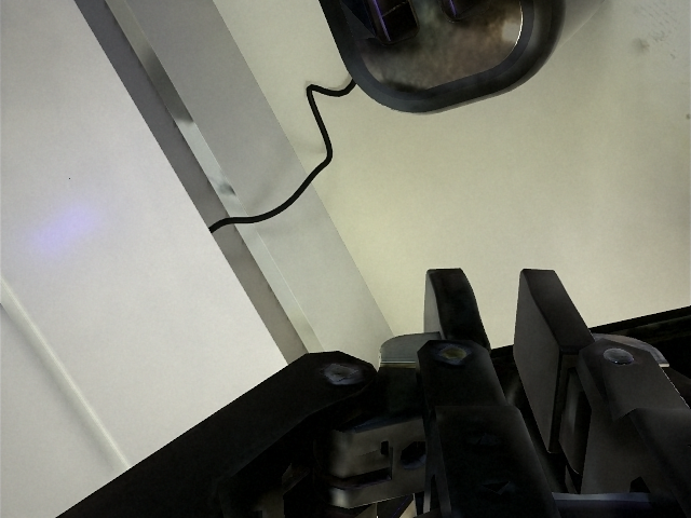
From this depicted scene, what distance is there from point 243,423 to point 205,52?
2.156 feet

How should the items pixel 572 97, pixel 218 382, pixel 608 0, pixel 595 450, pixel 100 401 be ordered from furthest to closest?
pixel 572 97, pixel 608 0, pixel 218 382, pixel 100 401, pixel 595 450

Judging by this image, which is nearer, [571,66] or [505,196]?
[571,66]

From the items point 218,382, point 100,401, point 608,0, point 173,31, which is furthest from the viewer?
point 173,31

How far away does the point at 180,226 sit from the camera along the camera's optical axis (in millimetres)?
227

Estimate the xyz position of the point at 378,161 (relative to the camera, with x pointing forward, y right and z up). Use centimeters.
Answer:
(75.5, 3.1, 9.3)

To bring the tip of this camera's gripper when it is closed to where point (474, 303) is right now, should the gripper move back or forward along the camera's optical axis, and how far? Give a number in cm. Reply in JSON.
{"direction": "back", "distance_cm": 2.2}

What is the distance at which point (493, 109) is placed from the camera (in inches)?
26.87

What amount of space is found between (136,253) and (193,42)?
0.542m

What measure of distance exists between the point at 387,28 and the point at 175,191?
31.3 centimetres

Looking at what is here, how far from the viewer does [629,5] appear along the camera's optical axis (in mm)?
600

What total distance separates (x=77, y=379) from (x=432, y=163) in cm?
57.5

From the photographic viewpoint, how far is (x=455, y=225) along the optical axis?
75.1 cm

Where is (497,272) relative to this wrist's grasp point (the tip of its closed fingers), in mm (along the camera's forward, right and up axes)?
(583, 113, -2)

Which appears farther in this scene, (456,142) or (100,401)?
(456,142)

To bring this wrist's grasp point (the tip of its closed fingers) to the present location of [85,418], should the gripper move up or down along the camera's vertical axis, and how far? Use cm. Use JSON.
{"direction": "down", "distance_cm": 2.7}

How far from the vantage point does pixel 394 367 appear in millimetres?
135

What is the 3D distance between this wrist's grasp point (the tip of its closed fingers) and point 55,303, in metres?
0.101

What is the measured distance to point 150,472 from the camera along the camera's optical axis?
99 mm

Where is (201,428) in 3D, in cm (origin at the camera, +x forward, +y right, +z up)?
(10.8, -2.0, -2.3)

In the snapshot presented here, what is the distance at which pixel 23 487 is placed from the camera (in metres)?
0.176

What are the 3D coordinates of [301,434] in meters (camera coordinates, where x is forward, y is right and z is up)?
(0.110, -0.006, -0.024)

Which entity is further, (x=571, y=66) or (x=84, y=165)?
(x=571, y=66)

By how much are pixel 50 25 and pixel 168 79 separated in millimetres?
482

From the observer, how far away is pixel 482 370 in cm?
12.1

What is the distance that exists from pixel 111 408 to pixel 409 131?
567 mm

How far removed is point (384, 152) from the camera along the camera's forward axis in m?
0.747
